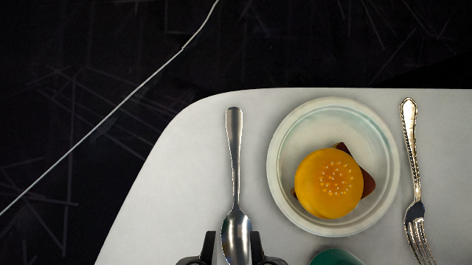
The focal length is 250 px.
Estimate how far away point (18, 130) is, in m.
0.95
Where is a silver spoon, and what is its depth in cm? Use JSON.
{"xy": [232, 221], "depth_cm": 27.1}
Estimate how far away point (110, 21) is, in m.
1.01
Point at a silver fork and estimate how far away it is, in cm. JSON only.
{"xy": [418, 210], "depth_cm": 29.1}
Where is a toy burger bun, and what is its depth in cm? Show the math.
Pixel: (338, 188)
Edges: (328, 148), (328, 219)
Size in pixels = 219 - 148 = 71 px
True size: about 7.3 cm
Distance from the camera = focal length * true size / size in pixels = 250 * 7.3 / 71 = 25.7 cm
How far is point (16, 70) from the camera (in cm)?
95.9
